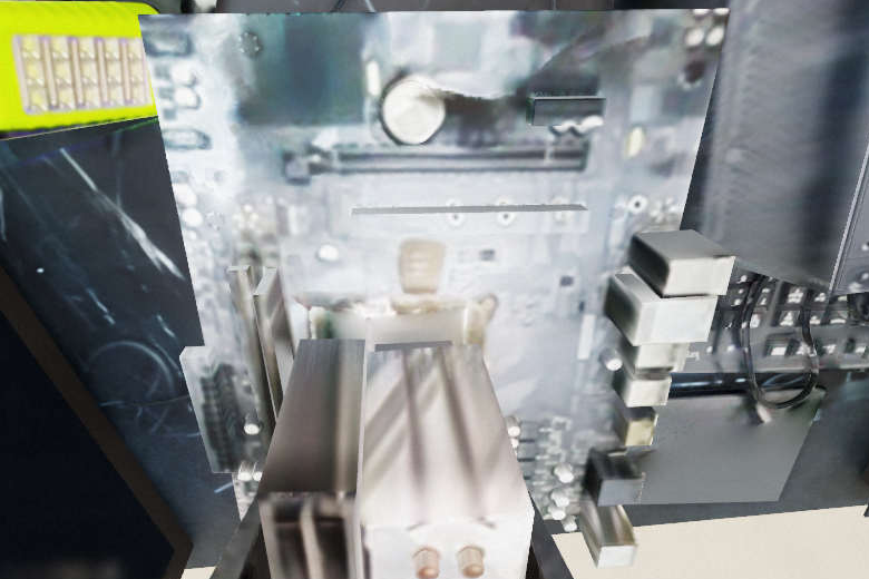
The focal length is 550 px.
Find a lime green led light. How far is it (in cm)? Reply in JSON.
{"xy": [65, 46], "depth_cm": 29.9}
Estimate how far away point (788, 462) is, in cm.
52.5
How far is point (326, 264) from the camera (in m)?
0.220
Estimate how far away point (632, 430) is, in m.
0.247
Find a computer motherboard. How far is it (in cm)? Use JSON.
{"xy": [410, 177], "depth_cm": 20.5}
